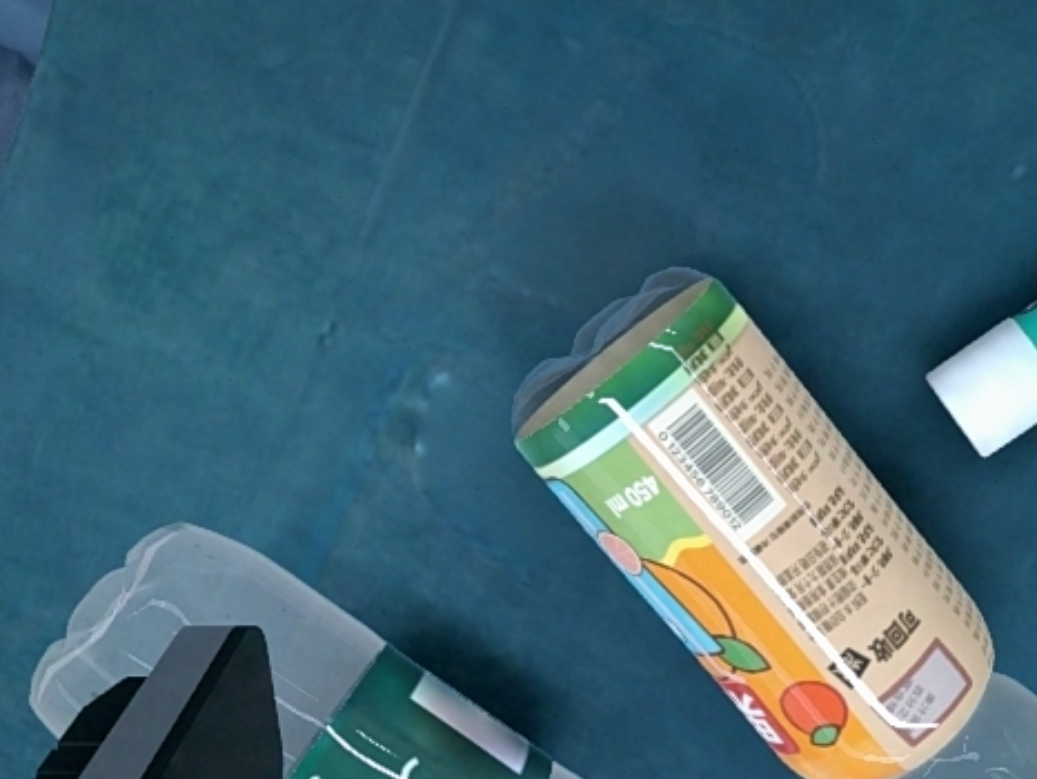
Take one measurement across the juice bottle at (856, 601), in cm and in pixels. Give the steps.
True size ≈ 5.9 cm
Edges: (736, 702), (927, 543)
Apparent size = √((927 − 736)² + (702 − 543)²) = 249 px
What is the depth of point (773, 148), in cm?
31.4
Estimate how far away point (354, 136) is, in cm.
31.8
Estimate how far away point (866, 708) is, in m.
0.285
